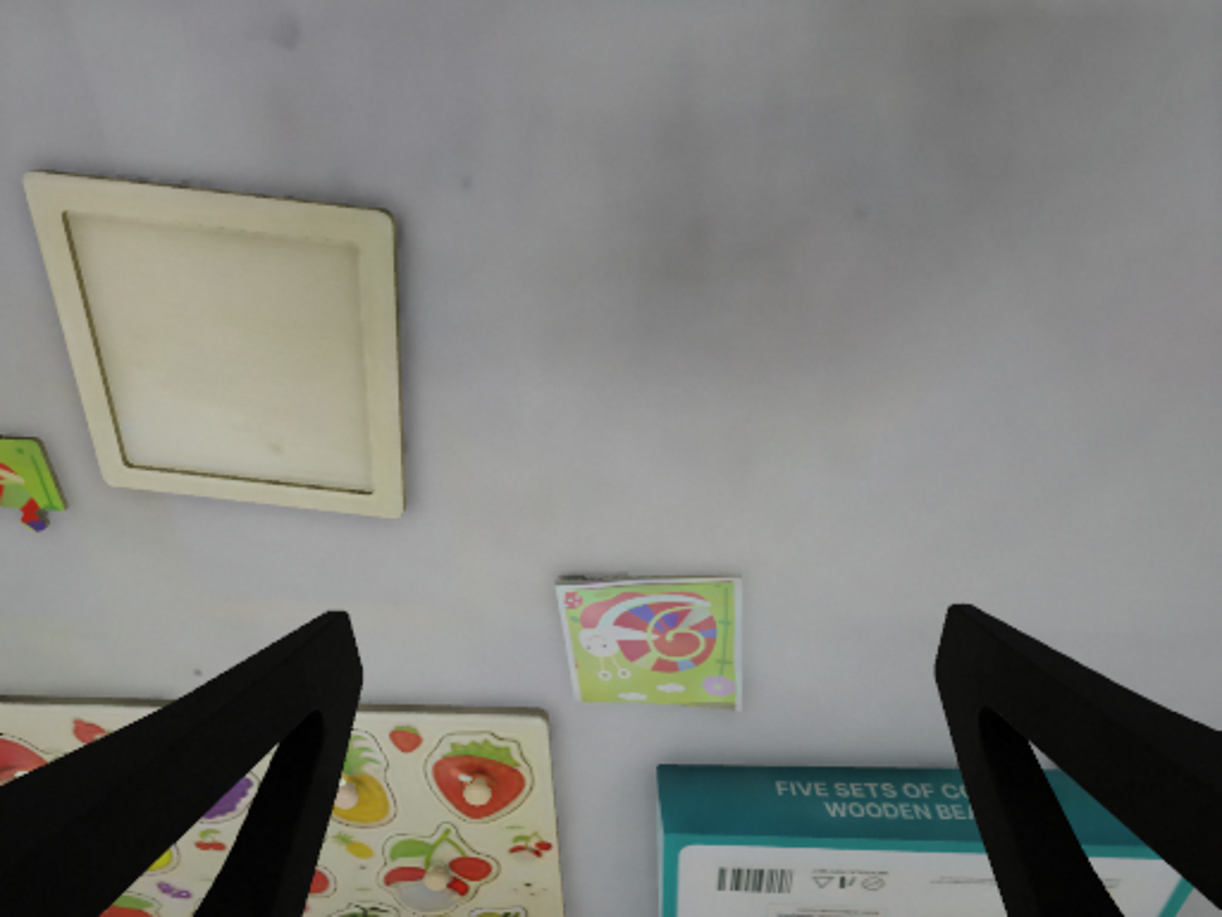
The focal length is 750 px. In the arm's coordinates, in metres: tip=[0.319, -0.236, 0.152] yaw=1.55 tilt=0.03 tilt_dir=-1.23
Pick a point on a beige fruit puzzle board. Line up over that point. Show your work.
Beige fruit puzzle board: at (526, 846)
Spot straight below the gripper: (652, 331)
Offset right in the image ≈ -0.061 m
Offset up in the image ≈ -0.251 m
Image right, in the arm's axes = (cos(yaw), sin(yaw)) = (cos(1.55), sin(1.55)) = (0.021, 1.000)
Image up, in the arm's axes = (-sin(yaw), cos(yaw)) = (-1.000, 0.021)
Move = offset right × image right + offset up × image up = -0.061 × (0.021, 1.000) + (-0.251) × (-1.000, 0.021) = (0.250, -0.066) m
Target = tip + move = (0.319, -0.236) + (0.250, -0.066) = (0.569, -0.302) m
Distance to move = √(0.250² + (-0.066)²) = 0.259 m
Lined up before the move (within 0.02 m)? 0.259 ≥ 0.02, so no
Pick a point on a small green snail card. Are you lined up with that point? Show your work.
Small green snail card: at (698, 617)
Spot straight below the gripper: (652, 331)
Offset right in the image ≈ 0.016 m
Offset up in the image ≈ -0.114 m
Image right, in the arm's axes = (cos(yaw), sin(yaw)) = (cos(1.55), sin(1.55)) = (0.021, 1.000)
Image up, in the arm's axes = (-sin(yaw), cos(yaw)) = (-1.000, 0.021)
Move = offset right × image right + offset up × image up = 0.016 × (0.021, 1.000) + (-0.114) × (-1.000, 0.021) = (0.114, 0.014) m
Target = tip + move = (0.319, -0.236) + (0.114, 0.014) = (0.433, -0.222) m
Distance to move = √(0.114² + 0.014²) = 0.115 m
Lined up (within 0.02 m)? 0.115 ≥ 0.02, so no
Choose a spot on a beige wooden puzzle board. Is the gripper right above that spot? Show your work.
Beige wooden puzzle board: at (304, 383)
Spot straight below the gripper: (652, 331)
Offset right in the image ≈ -0.113 m
Offset up in the image ≈ -0.015 m
Image right, in the arm's axes = (cos(yaw), sin(yaw)) = (cos(1.55), sin(1.55)) = (0.021, 1.000)
Image up, in the arm's axes = (-sin(yaw), cos(yaw)) = (-1.000, 0.021)
Move = offset right × image right + offset up × image up = -0.113 × (0.021, 1.000) + (-0.015) × (-1.000, 0.021) = (0.013, -0.113) m
Target = tip + move = (0.319, -0.236) + (0.013, -0.113) = (0.332, -0.349) m
Distance to move = √(0.013² + (-0.113)²) = 0.114 m
Lined up (within 0.02 m)? 0.114 ≥ 0.02, so no
